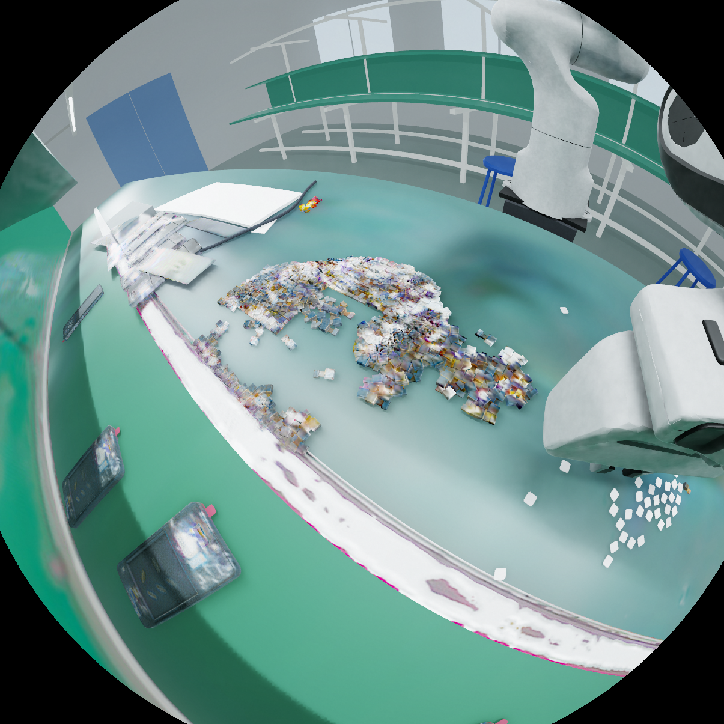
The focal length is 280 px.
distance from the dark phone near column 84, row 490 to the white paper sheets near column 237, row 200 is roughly 63 cm
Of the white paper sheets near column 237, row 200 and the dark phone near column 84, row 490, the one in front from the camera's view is the dark phone.
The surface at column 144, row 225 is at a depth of 61 cm.
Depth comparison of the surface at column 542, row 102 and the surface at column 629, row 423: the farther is the surface at column 542, row 102.
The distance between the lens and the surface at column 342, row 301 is 30 cm.
